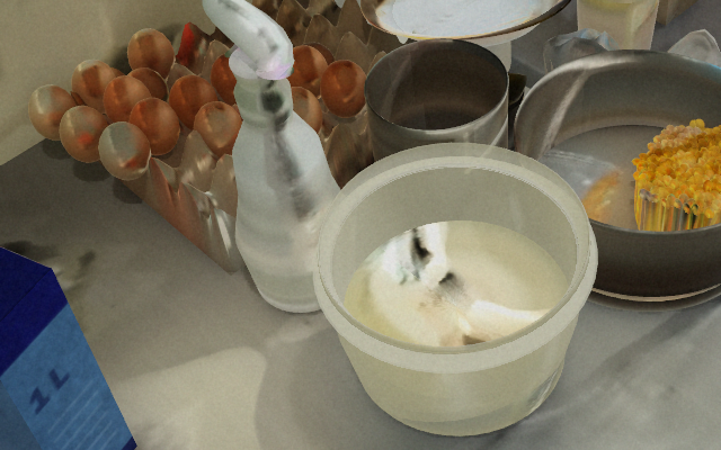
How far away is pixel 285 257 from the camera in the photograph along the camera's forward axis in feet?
2.576

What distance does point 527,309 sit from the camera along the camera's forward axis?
0.759 metres

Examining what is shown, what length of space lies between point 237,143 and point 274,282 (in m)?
0.114

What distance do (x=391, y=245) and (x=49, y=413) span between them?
27.2cm

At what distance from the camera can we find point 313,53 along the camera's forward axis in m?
0.931

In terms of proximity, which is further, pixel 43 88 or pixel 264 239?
pixel 43 88

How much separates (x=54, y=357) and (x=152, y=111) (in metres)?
0.293

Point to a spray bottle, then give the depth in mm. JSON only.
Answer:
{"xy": [277, 167], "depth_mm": 740}

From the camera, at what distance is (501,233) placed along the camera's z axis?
2.647ft

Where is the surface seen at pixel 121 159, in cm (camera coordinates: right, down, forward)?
(-19.3, -5.3, 88.3)

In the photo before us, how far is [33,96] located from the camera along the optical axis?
0.942 metres

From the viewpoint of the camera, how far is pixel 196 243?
2.963 ft

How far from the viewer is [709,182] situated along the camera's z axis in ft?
2.562

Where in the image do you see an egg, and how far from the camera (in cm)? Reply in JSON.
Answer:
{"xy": [82, 125], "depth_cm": 91.1}

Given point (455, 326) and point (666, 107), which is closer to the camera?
point (455, 326)

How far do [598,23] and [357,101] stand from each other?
0.232 m

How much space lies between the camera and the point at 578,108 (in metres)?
0.893

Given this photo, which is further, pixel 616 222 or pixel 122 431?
pixel 616 222

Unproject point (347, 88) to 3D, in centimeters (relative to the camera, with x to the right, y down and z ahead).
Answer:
(-1.1, -11.3, 90.4)
